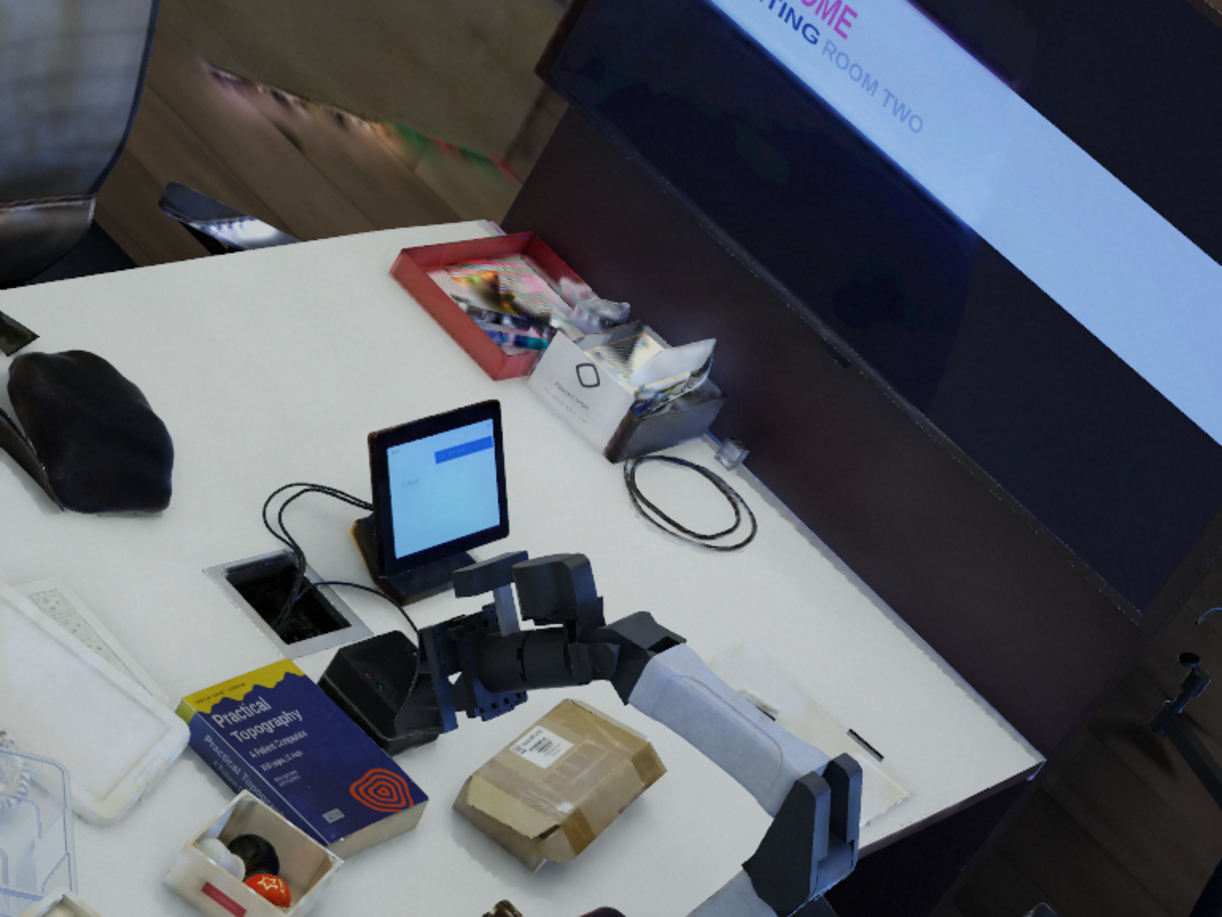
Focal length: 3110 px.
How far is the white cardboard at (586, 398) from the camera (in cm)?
459.0
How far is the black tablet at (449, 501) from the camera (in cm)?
402.6
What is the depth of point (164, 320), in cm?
406.8
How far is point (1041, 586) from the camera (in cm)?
426.7
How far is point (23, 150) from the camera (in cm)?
429.1
